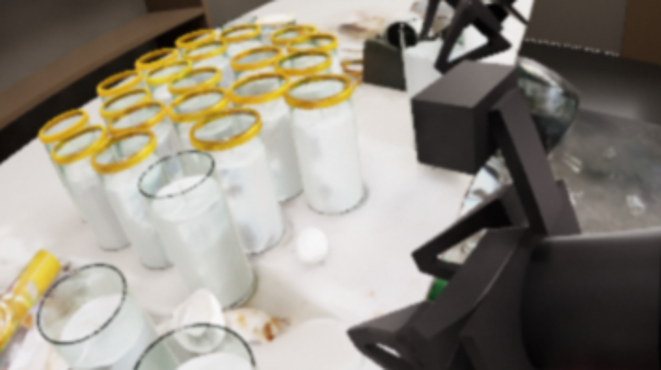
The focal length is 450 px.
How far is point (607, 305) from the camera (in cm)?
12.4
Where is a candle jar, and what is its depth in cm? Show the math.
Location: (198, 246)
Edge pixels: (163, 243), (234, 220)
Span in pixels = sqrt((234 - 163)^2 + (243 - 220)^2) = 75 px
Actual span ≈ 6.7 cm
Depth = focal length * actual span / span in pixels = 450 * 6.7 / 75 = 40.2 cm
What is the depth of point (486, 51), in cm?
40.1
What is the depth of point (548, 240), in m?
0.163
